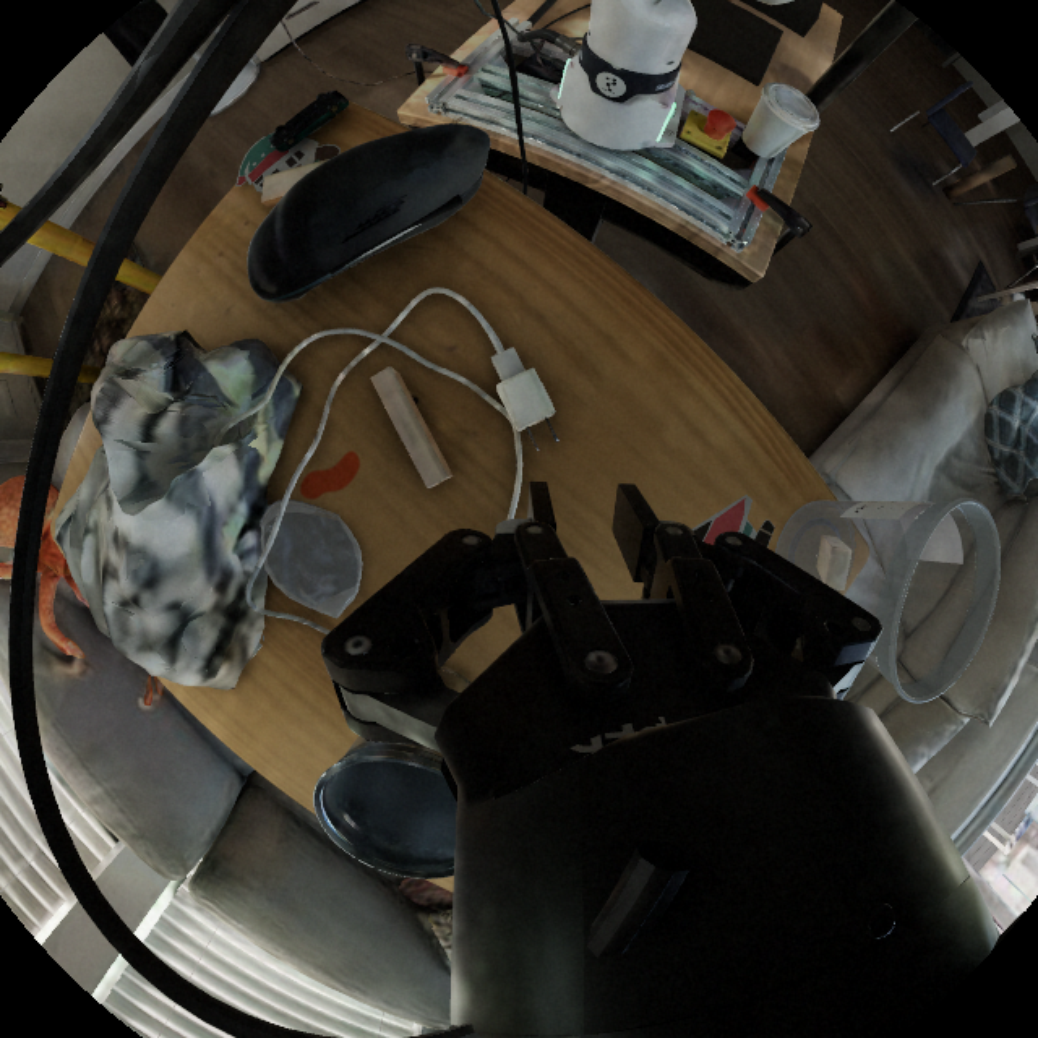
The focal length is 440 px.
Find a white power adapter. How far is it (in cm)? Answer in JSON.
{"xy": [526, 386], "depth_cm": 24.2}
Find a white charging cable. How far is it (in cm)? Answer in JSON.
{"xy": [508, 364], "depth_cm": 24.4}
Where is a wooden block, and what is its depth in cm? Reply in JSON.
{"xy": [388, 378], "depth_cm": 24.1}
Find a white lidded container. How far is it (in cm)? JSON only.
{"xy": [769, 138], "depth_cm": 38.4}
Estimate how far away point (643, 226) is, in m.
0.575
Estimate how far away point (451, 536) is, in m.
0.121
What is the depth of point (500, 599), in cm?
12.6
